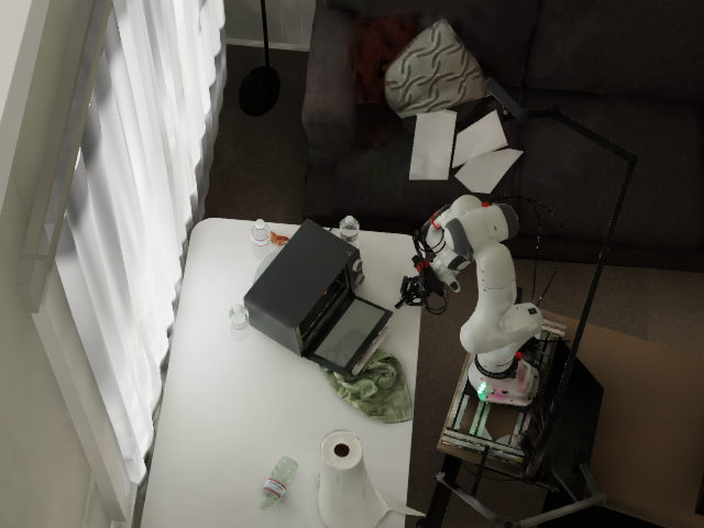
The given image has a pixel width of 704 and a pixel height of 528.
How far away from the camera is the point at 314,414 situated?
451.5cm

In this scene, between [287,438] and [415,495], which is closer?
[287,438]

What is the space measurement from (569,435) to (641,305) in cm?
135.9

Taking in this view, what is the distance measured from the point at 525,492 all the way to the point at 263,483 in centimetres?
120.8

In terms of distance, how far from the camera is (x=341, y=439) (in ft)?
13.697

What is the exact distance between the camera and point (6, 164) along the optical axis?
308.7 centimetres

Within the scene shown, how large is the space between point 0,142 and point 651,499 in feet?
7.701

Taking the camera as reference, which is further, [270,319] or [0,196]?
[270,319]

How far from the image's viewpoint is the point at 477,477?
441.6 cm

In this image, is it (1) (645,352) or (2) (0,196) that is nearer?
(2) (0,196)

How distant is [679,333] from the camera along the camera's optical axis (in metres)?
5.511

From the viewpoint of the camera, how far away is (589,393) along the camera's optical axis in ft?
14.601

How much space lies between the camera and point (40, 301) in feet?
10.002

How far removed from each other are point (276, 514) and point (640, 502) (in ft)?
3.679

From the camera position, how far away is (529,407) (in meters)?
4.502

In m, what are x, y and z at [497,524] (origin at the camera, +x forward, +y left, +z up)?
(4.040, -0.413, -0.737)

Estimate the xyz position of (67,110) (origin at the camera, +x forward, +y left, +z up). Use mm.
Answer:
(3158, 629, 340)
